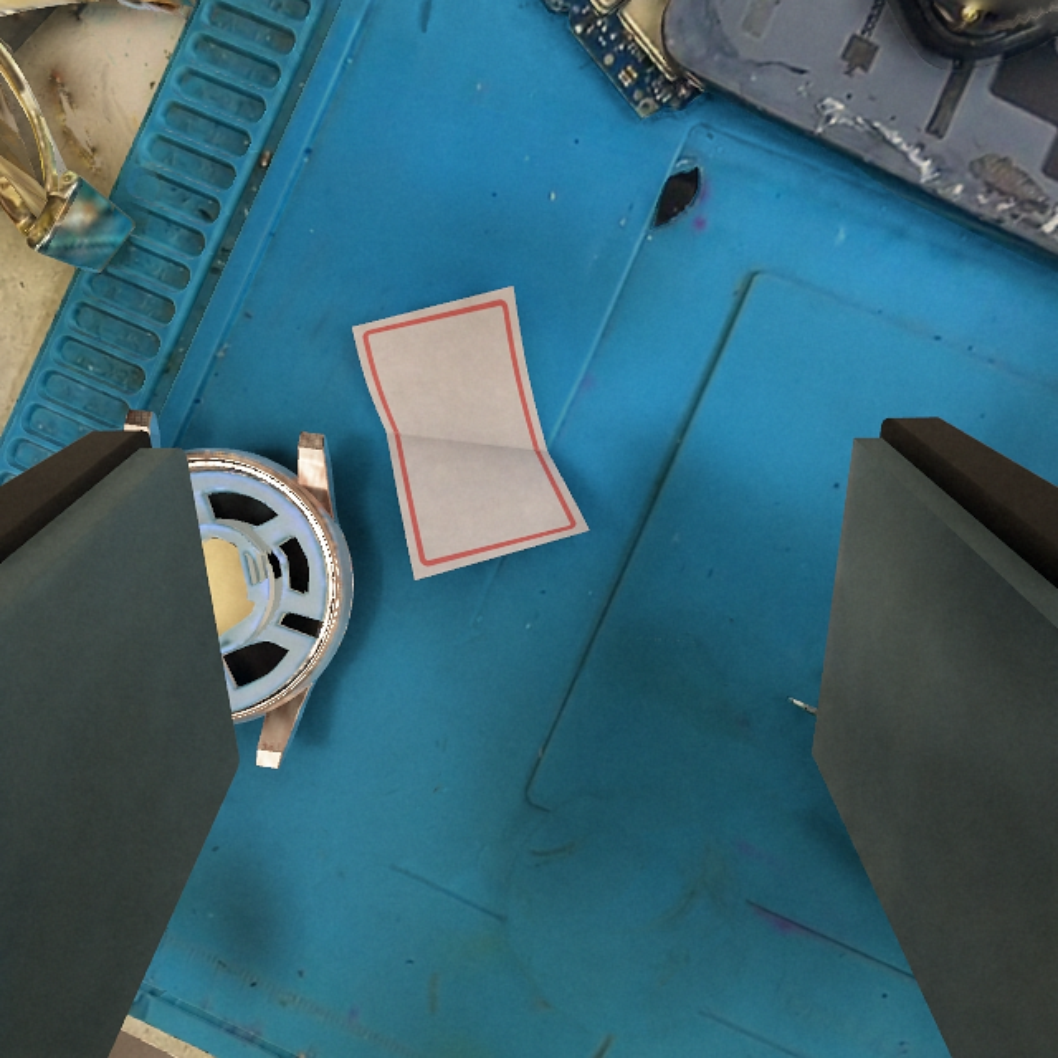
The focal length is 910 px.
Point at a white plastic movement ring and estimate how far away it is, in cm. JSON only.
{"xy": [270, 627], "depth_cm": 14.3}
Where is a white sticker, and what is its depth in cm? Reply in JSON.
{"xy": [480, 382], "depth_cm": 15.1}
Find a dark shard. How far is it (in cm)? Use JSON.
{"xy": [675, 204], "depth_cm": 15.0}
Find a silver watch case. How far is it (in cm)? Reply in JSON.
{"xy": [280, 714], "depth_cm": 14.4}
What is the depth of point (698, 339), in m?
0.152
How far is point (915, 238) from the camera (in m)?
0.150
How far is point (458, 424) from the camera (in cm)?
15.1
